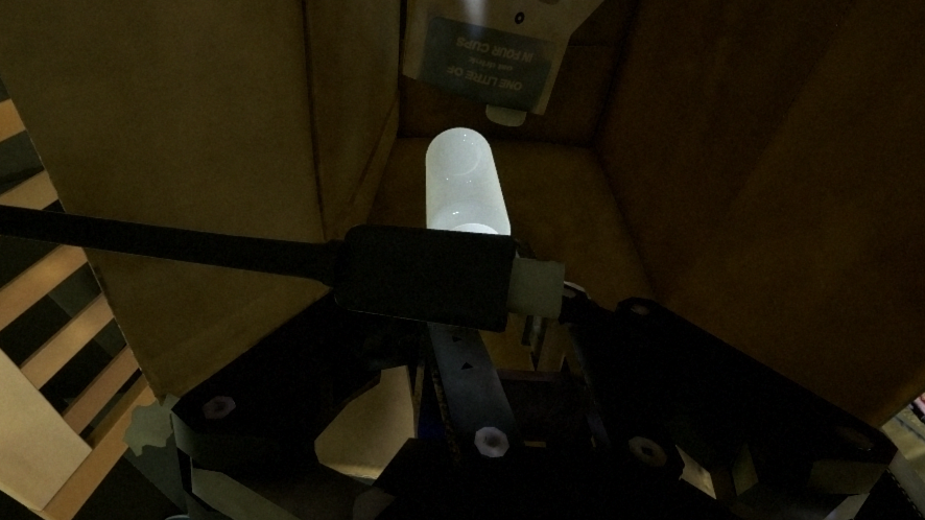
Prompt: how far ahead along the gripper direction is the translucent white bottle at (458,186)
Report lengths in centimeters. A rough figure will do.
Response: 2 cm

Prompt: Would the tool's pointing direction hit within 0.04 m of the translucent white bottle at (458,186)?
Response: Yes

